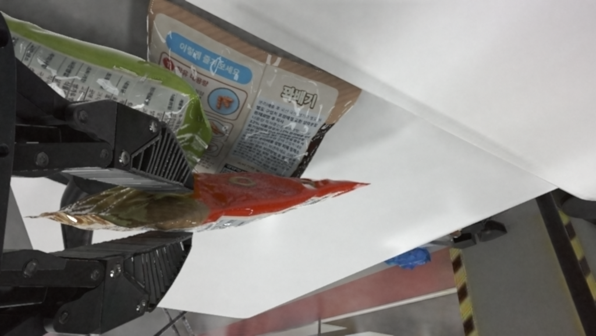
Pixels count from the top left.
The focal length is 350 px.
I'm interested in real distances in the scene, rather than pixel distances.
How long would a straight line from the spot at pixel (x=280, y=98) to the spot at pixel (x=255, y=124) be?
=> Around 1.2 in, point to point.
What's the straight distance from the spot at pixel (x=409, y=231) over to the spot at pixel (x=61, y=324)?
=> 19.6 in
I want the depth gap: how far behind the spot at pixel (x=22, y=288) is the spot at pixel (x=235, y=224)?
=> 4.6 in.
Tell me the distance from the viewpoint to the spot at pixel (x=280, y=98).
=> It's about 10.9 in away.
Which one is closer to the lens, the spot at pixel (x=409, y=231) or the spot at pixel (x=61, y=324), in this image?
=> The spot at pixel (x=61, y=324) sits closer.
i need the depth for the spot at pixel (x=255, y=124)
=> It's 11.2 in away.
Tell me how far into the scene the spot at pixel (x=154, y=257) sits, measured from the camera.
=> I'd say 5.9 in.
